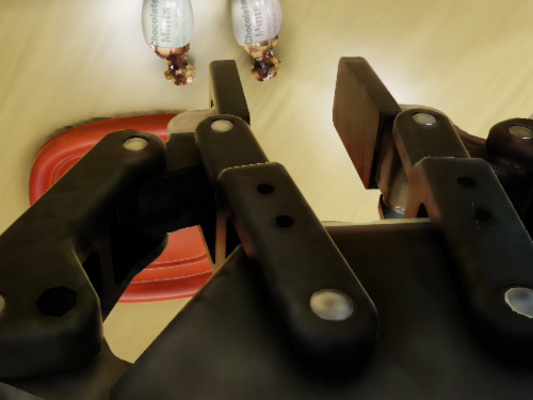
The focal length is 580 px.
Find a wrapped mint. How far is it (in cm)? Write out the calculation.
Pixel: (254, 29)
Endpoints: (231, 16), (281, 16)
Apparent size = 281 - 231 = 50 px
True size ~ 2.0 cm
Depth = focal length * true size / apparent size = 580 * 2.0 / 50 = 23.2 cm
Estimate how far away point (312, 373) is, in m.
0.07
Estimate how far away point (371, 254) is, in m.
0.09
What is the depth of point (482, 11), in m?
0.25
